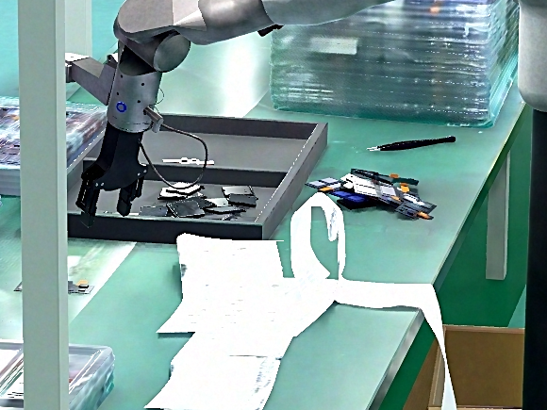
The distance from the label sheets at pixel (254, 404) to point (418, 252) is 0.60 meters.
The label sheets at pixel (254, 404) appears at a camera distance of 3.98 meters.
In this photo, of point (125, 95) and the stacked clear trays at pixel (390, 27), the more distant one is the stacked clear trays at pixel (390, 27).
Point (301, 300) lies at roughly 4.32 meters from the camera.
